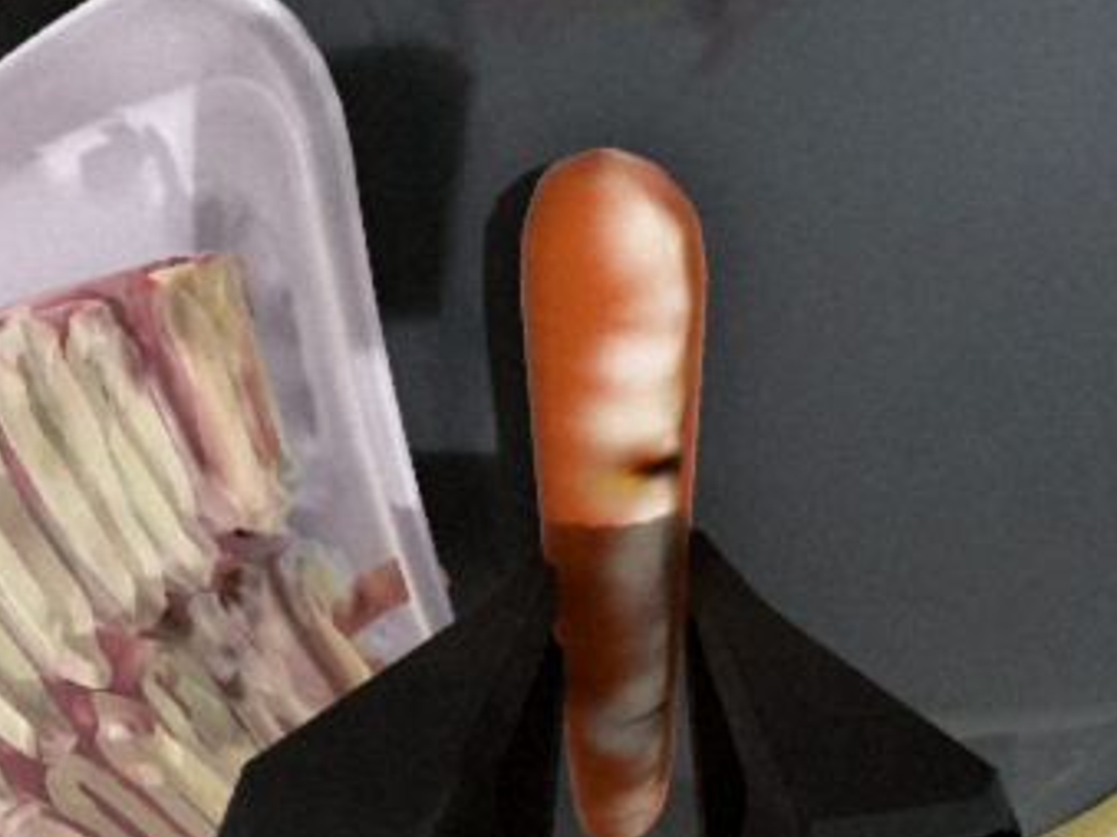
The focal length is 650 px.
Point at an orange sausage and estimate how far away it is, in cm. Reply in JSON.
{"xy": [607, 525], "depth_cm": 8.8}
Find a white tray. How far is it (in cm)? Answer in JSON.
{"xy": [209, 123], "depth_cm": 8.1}
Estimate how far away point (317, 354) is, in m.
0.104
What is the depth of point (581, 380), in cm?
7.6
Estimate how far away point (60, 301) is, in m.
0.076
